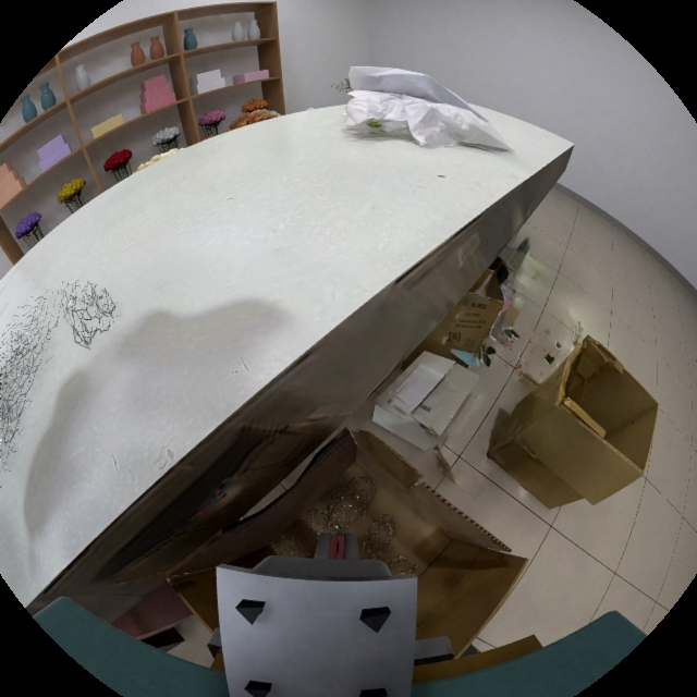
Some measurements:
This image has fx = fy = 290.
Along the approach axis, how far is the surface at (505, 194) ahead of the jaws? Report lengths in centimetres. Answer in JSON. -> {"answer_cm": 19.2}
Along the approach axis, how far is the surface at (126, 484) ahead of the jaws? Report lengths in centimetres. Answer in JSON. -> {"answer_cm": 1.0}
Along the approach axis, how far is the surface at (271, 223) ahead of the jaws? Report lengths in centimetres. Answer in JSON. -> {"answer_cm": 13.6}
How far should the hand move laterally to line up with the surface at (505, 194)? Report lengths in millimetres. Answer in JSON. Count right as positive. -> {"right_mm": 221}
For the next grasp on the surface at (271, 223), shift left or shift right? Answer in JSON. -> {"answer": "left"}
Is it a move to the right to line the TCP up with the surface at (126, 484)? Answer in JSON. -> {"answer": false}
